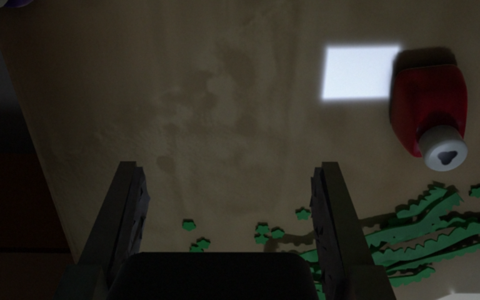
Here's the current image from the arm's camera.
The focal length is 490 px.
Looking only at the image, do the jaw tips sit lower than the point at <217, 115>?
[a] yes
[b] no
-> [a] yes
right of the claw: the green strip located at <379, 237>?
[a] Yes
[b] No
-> [a] Yes
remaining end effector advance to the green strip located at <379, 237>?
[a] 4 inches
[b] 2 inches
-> [b] 2 inches
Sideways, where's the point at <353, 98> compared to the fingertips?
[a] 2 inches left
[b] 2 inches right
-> [b] 2 inches right
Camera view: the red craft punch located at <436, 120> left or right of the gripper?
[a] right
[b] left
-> [a] right
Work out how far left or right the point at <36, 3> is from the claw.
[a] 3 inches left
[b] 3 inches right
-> [a] 3 inches left
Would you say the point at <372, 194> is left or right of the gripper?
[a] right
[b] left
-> [a] right
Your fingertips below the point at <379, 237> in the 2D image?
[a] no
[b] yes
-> [a] no
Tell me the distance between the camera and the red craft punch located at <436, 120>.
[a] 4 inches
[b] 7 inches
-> [b] 7 inches
